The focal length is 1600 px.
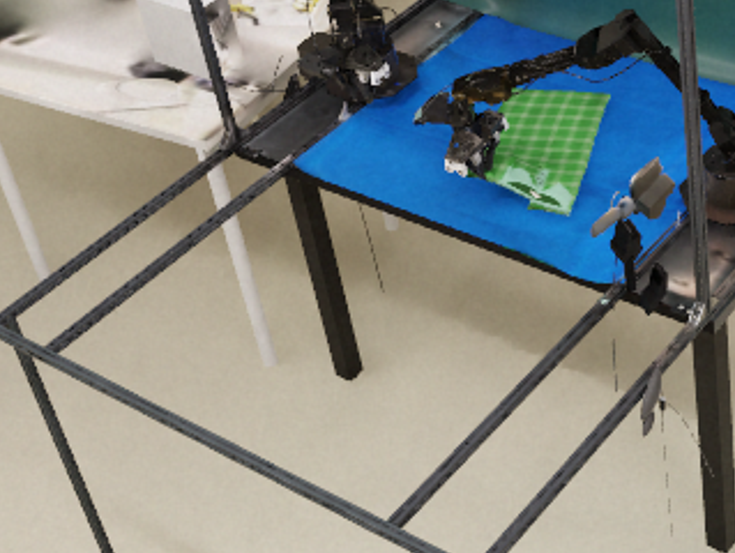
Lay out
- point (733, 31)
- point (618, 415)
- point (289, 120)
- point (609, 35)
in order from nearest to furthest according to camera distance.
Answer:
1. point (618, 415)
2. point (609, 35)
3. point (733, 31)
4. point (289, 120)

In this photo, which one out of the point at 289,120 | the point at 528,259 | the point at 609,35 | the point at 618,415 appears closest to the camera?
the point at 618,415

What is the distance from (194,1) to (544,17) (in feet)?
2.77

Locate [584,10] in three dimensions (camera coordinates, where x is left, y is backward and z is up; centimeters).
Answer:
(-48.5, -356.6, 59.7)

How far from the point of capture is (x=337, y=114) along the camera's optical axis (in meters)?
3.53

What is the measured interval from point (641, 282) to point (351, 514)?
2.395 ft

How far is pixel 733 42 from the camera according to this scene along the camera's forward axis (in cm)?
333.7

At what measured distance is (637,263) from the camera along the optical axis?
2918 millimetres

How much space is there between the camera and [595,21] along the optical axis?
3554 mm

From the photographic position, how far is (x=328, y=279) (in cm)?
374.1

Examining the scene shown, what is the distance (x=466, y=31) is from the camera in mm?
3703

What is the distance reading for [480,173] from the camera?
311.4 centimetres

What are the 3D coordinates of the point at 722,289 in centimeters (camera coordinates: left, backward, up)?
(-63.3, -282.8, -2.3)

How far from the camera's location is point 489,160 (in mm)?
3118

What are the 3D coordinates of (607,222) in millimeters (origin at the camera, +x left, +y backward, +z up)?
(-409, -2716, 92)

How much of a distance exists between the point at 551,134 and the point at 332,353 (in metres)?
0.90

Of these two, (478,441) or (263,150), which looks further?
(263,150)

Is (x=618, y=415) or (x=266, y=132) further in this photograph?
(x=266, y=132)

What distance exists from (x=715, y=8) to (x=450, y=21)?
691 mm

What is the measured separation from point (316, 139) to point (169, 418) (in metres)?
0.84

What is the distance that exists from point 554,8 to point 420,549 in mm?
1571

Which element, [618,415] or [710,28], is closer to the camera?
[618,415]

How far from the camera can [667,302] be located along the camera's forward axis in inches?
112.44
